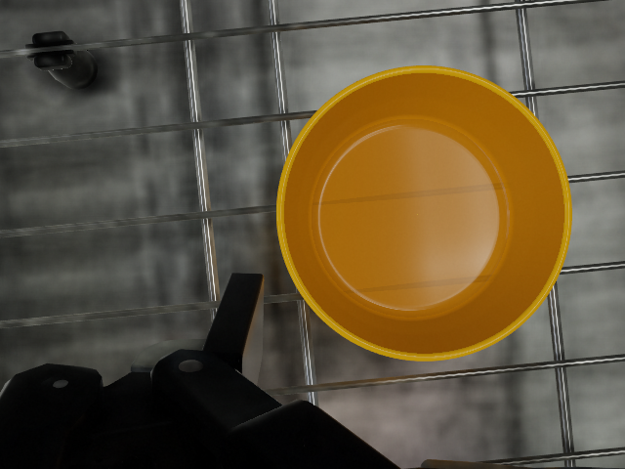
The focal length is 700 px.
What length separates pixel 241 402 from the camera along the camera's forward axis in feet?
0.329

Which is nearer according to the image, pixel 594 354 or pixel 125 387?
pixel 125 387

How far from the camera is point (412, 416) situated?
0.232m

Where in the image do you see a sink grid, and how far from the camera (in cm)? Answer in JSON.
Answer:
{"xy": [77, 76], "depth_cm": 22.1}

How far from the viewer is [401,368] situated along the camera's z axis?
0.232m

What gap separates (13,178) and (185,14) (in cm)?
8.0

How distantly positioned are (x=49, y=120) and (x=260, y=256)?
83mm

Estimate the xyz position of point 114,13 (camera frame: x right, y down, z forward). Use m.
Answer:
(-0.065, -0.073, 0.231)

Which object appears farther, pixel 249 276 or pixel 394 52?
pixel 394 52

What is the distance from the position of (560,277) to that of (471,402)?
2.01 inches

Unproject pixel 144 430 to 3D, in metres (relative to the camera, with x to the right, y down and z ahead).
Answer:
(-0.025, 0.029, 0.105)

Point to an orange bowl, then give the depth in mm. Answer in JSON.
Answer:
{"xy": [456, 242], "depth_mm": 203}

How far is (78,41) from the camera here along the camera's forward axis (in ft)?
0.758

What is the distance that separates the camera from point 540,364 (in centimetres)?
20.3

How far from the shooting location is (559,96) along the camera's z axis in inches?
9.12

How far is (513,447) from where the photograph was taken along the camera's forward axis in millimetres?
232

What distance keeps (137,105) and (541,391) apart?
16.4 cm

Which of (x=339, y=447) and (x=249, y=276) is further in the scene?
(x=249, y=276)

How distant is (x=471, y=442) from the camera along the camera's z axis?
0.761ft
